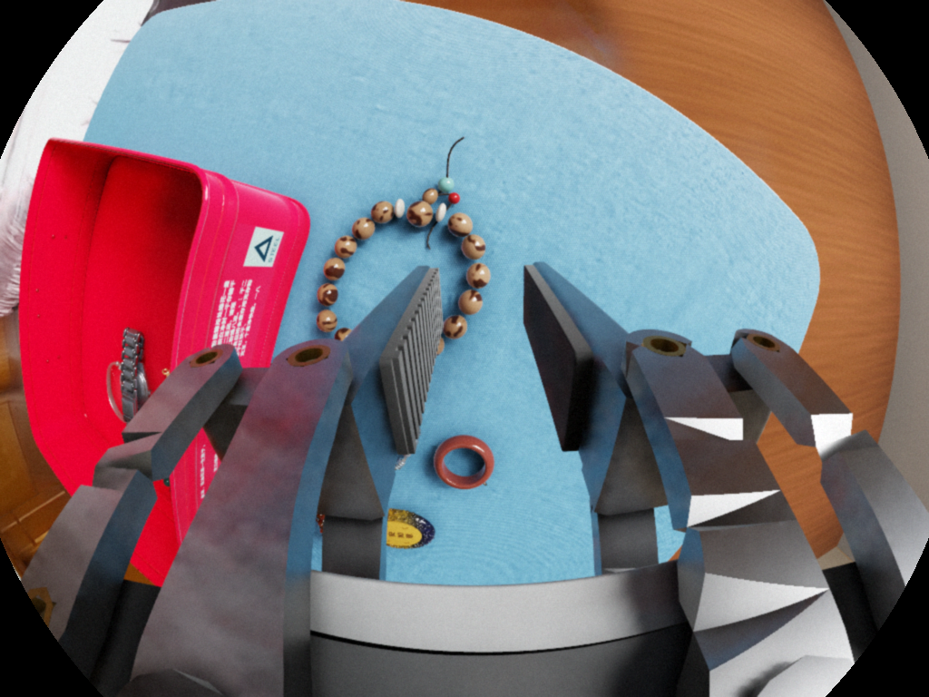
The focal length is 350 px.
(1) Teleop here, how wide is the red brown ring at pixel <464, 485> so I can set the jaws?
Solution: 28 mm.
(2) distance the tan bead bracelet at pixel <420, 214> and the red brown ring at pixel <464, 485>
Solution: 122 mm.
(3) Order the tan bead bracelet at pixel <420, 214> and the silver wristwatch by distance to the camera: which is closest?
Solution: The tan bead bracelet.
